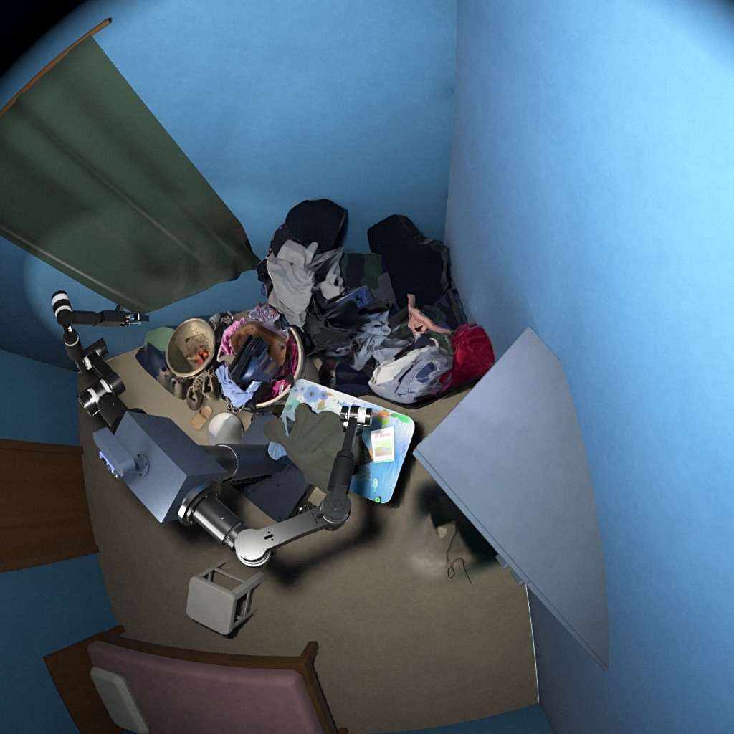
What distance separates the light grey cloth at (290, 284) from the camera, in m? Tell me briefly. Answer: About 1.45 m.
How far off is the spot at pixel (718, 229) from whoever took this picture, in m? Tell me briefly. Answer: I'd estimate 0.28 m.
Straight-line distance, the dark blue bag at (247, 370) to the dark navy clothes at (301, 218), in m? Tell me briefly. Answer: Looks like 0.72 m.
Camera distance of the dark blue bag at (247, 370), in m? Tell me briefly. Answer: 1.46 m, roughly.
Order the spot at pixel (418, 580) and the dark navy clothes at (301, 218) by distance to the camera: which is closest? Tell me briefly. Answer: The dark navy clothes at (301, 218), by the look of it.
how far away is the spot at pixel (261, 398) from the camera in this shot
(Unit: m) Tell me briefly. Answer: 1.66 m from the camera.
